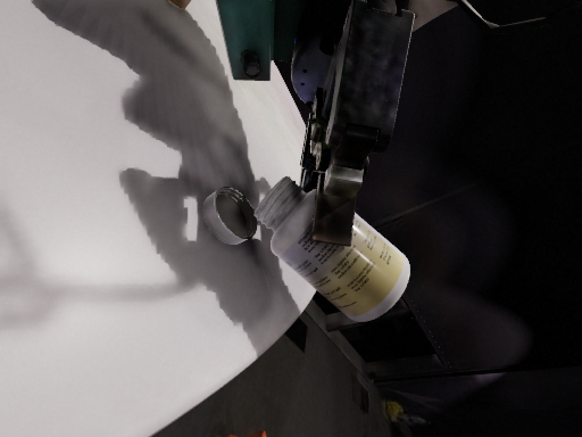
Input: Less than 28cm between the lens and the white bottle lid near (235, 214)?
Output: Yes.
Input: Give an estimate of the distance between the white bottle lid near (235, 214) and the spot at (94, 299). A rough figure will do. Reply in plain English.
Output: The vector from the white bottle lid near (235, 214) to the spot at (94, 299) has a length of 9cm.
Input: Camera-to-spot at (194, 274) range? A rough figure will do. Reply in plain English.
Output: Measured from the camera, the spot at (194, 274) is 11cm away.
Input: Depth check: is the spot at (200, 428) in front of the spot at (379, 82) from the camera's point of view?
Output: No.
